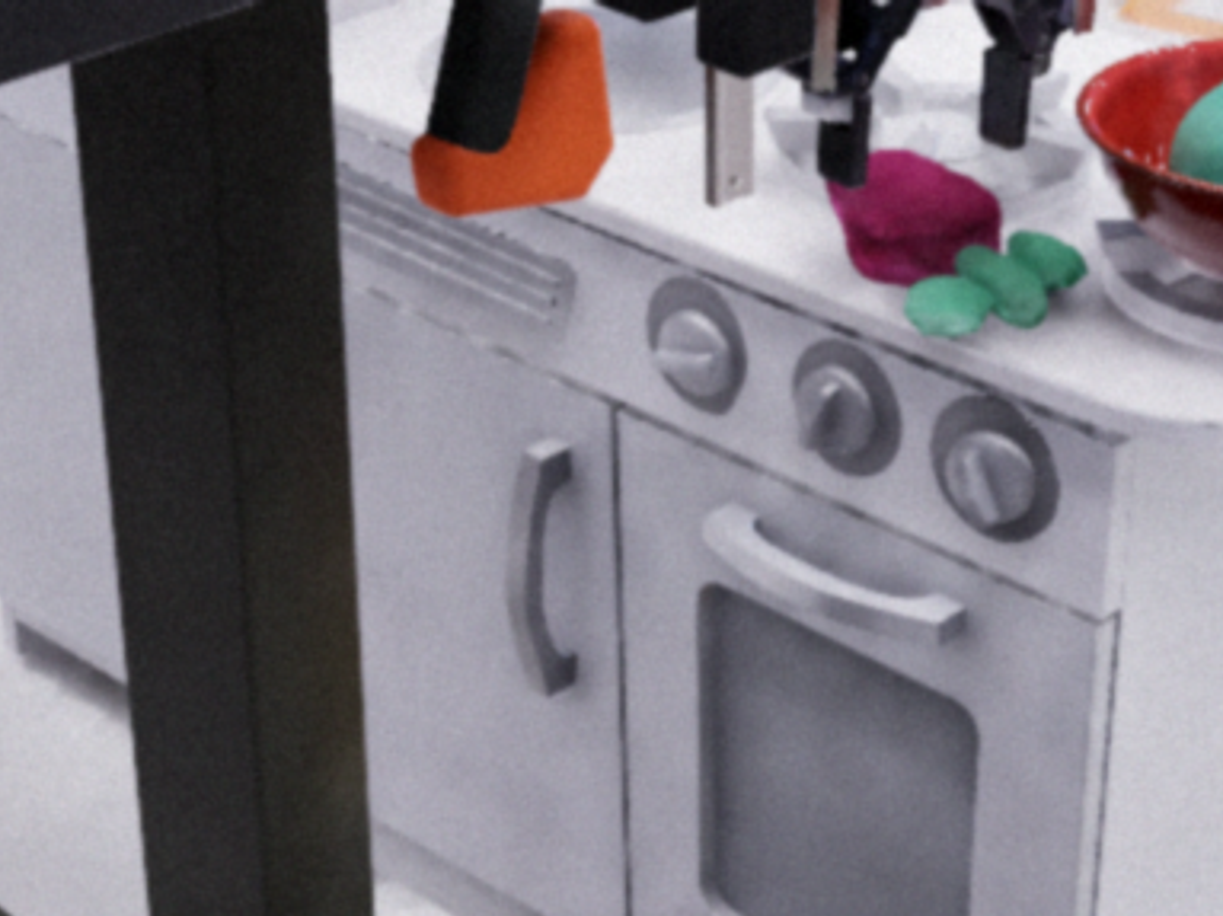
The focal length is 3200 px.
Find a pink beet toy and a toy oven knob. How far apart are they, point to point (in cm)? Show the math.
Pink beet toy: pixel (965, 279), depth ≈ 119.7 cm
Toy oven knob: pixel (975, 483), depth ≈ 119.6 cm
Gap in the image plane ≈ 7.6 cm
Depth gap = 119.7 - 119.6 = 0.1 cm
Straight-line distance = √(gap in the image plane² + depth gap²) = √(7.6² + 0.1²) = 7.6 cm
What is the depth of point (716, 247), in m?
1.265
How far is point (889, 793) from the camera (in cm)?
132.4
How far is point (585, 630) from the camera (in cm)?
142.0
